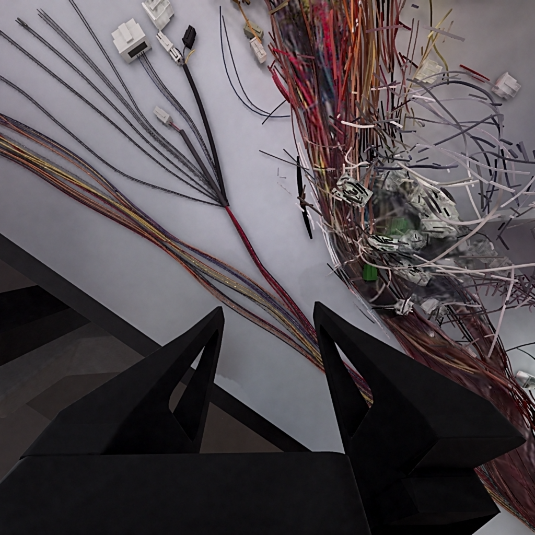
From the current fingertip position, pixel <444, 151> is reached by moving 118 millimetres to the right, 94 millimetres up and 50 millimetres forward.
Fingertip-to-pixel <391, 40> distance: 334 millimetres.
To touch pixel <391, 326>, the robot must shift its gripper 182 millimetres to the right, 114 millimetres down and 85 millimetres forward.
